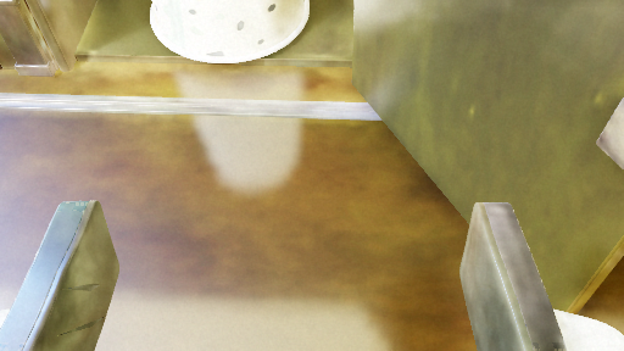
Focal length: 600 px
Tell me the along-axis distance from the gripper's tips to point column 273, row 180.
0.118 metres
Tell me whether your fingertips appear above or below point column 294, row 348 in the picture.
Above
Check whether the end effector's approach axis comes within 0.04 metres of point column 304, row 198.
No
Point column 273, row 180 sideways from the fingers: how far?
0.013 metres left
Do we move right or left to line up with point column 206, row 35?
Left
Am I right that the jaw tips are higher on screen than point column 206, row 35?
No
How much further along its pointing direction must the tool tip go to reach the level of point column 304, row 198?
0.108 metres
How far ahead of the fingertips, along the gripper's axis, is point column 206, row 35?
0.182 metres
